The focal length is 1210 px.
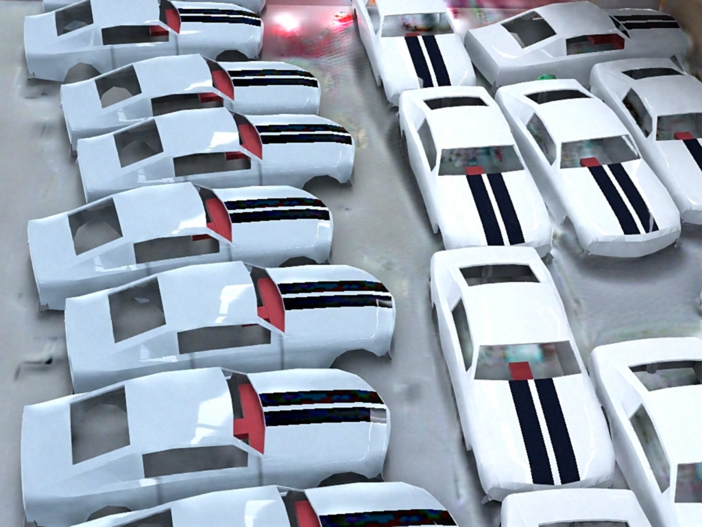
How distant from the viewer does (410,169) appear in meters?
0.599

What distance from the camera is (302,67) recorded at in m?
0.677

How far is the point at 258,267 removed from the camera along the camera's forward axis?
0.497m

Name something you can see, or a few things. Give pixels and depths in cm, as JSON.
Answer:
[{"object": "toy car", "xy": [329, 307], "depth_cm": 48.2}]

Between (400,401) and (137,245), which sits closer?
(400,401)

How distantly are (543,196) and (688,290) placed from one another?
8.7 centimetres

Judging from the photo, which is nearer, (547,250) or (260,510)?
(260,510)

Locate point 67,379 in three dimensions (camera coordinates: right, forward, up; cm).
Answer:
(-11.2, 47.6, -4.6)

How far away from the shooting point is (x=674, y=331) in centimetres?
50.9

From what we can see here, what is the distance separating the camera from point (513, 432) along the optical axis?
0.432m

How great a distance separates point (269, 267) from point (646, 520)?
196 mm

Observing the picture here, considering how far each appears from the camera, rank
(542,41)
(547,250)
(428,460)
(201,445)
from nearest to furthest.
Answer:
1. (201,445)
2. (428,460)
3. (547,250)
4. (542,41)

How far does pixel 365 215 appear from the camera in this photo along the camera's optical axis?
56.8cm

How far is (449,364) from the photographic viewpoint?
47.6cm

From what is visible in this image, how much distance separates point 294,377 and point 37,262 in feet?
0.418

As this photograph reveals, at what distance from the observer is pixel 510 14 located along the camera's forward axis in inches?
28.98

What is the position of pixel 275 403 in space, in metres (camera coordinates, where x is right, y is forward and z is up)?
(-0.027, 0.437, -0.051)

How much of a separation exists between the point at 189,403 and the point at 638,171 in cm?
25.5
